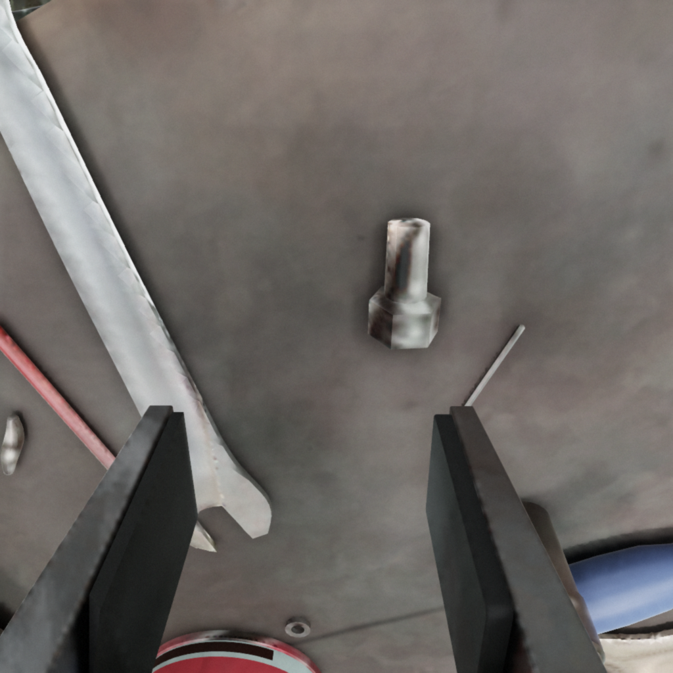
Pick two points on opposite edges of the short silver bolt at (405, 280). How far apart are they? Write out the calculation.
True size ≈ 2.9 cm
Edge pixels: (402, 348), (408, 217)
Size in the image = √((408 − 402)² + (348 − 217)²) = 131 px
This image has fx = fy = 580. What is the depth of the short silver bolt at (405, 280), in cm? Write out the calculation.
Distance = focal length × true size / size in the image = 580 × 2.9 / 131 = 12.8 cm
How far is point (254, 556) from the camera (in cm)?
19.2
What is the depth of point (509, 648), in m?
0.068
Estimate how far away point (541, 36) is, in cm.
11.2
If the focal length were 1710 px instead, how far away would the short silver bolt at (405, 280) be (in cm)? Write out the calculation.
Distance = focal length × true size / size in the image = 1710 × 2.9 / 131 = 37.9 cm
